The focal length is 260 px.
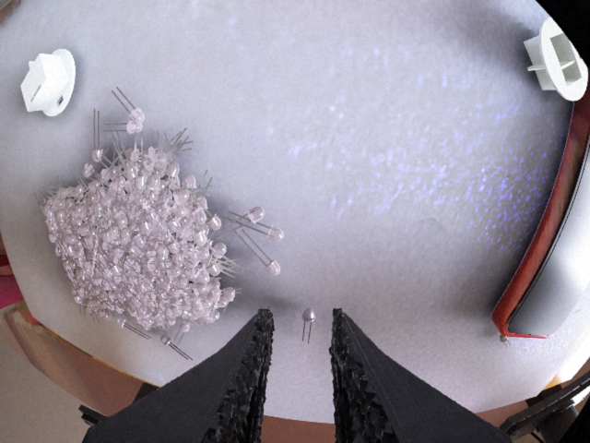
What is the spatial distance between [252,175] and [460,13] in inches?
3.85

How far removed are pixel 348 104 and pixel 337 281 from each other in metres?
0.066

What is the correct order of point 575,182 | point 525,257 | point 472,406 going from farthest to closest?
point 472,406 → point 525,257 → point 575,182

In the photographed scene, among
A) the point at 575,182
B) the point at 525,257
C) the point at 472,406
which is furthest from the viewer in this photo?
the point at 472,406

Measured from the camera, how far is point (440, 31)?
63 mm

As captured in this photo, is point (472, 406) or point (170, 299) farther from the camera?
point (472, 406)

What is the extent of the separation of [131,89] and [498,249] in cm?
16.4

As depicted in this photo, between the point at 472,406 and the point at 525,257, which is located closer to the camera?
the point at 525,257

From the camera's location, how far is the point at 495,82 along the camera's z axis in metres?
0.066

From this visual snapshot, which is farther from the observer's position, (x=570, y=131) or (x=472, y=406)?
(x=472, y=406)

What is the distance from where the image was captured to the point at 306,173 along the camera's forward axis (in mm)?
86

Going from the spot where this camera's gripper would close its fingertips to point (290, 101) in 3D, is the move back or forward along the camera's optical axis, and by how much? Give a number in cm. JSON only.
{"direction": "back", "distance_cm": 1.9}

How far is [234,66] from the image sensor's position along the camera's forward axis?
0.242ft

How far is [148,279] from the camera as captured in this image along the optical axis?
9.1 centimetres

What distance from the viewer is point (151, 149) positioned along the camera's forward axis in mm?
80

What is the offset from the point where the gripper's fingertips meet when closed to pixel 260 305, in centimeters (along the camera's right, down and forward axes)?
(-1.7, -0.3, 1.2)

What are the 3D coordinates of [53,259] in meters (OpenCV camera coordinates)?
(-0.153, 0.024, 0.114)

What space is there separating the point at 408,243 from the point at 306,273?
4.1cm

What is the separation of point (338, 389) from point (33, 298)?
0.245 m

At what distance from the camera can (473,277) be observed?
96 millimetres

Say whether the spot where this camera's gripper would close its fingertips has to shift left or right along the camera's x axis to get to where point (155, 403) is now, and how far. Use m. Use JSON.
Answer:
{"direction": "left", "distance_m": 0.028}

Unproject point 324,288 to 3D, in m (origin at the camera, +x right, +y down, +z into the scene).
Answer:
(0.012, 0.027, 0.102)

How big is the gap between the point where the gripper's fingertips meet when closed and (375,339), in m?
0.042

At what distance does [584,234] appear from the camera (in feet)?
0.220

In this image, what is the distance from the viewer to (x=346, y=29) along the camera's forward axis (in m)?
0.067

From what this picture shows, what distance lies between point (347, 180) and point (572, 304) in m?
0.147

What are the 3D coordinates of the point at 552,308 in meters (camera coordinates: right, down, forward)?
(0.131, 0.044, 0.081)
